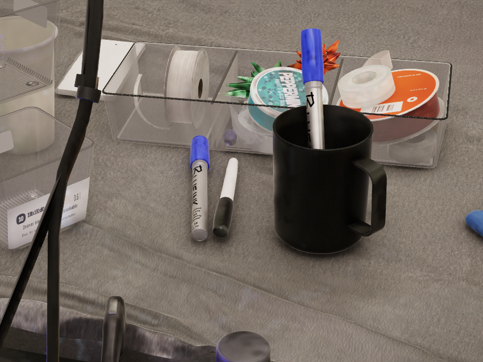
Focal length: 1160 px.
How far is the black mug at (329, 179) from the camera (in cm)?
98.9
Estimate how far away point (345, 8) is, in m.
1.446
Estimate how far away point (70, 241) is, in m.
1.003
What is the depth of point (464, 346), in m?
0.872
